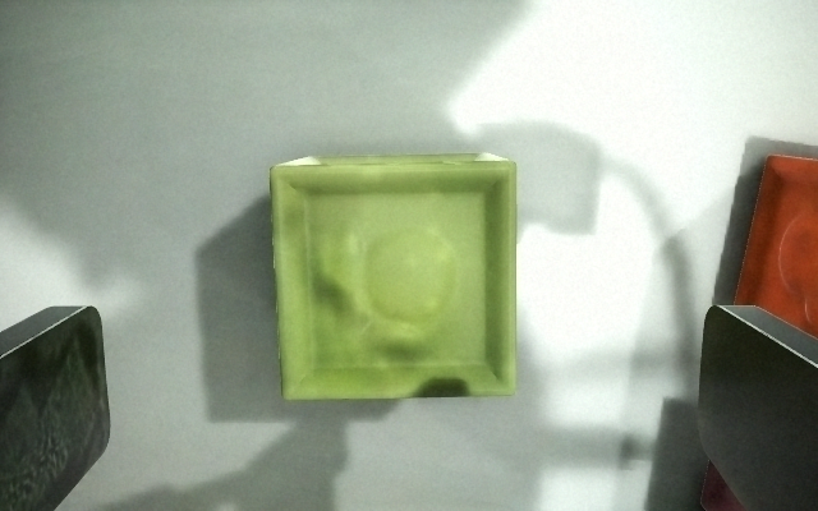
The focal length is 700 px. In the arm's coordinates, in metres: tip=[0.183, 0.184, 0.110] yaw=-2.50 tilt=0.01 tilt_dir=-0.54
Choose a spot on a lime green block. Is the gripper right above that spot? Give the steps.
Lime green block: pixel (442, 293)
Going straight down, the gripper lands at: (407, 287)
Gap right in the image ≈ 0.008 m
Gap up in the image ≈ -0.001 m
Image right, in the arm's axes = (cos(yaw), sin(yaw)) = (cos(-2.50), sin(-2.50)) = (-0.801, -0.598)
Image up, in the arm's axes = (-sin(yaw), cos(yaw)) = (0.598, -0.801)
Move = gap right × image right + gap up × image up = 0.008 × (-0.801, -0.598) + (-0.001) × (0.598, -0.801) = (-0.007, -0.004) m
Goal = tip + move = (0.183, 0.184) + (-0.007, -0.004) = (0.176, 0.180) m
Length of the move = √((-0.007)² + (-0.004)²) = 0.008 m
Lined up (within 0.02 m)? 0.008 < 0.02, so yes
